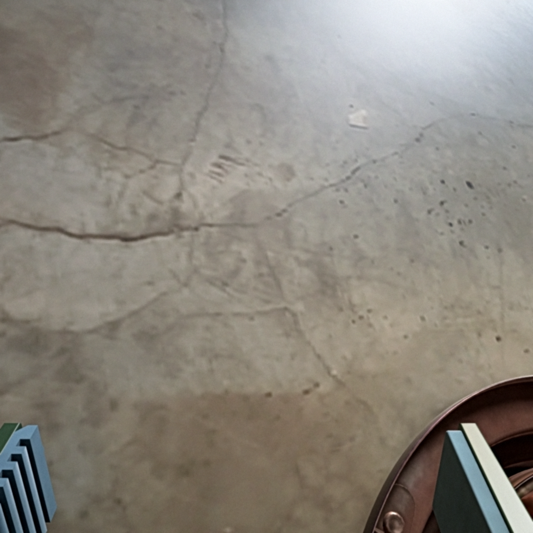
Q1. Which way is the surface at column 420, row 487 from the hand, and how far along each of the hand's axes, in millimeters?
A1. right 55mm, down 48mm, forward 38mm

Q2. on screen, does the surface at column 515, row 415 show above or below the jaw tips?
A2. above

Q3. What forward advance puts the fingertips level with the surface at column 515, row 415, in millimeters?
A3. approx. 66mm

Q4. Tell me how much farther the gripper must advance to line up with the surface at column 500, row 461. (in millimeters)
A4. approx. 59mm

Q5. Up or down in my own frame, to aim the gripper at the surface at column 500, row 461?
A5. down

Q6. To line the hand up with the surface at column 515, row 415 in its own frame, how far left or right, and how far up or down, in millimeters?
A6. right 96mm, down 43mm

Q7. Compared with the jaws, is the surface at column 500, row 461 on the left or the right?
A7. right

